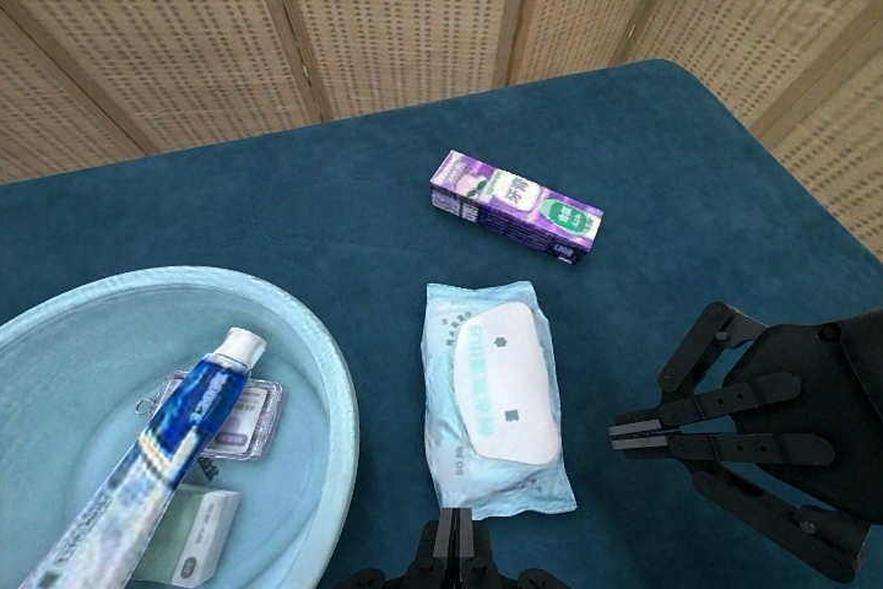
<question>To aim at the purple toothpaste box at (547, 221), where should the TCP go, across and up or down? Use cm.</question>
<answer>right by 8.7, up by 20.4</answer>
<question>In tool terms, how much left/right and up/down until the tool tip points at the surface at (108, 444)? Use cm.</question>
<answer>left by 27.8, up by 0.1</answer>
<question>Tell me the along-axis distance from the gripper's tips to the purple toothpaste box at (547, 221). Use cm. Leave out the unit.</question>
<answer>18.1</answer>
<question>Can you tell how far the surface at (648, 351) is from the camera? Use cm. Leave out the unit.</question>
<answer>34.5</answer>
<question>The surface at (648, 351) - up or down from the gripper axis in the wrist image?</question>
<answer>up</answer>
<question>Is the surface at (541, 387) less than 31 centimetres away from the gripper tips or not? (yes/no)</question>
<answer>Yes.</answer>
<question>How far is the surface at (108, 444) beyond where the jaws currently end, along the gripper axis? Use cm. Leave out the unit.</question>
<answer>12.0</answer>
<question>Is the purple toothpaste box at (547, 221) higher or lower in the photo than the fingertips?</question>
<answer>Higher.</answer>
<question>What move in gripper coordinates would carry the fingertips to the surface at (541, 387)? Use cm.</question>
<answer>right by 6.3, up by 4.7, forward by 11.5</answer>
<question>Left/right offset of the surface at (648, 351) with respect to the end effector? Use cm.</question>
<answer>right by 18.9</answer>
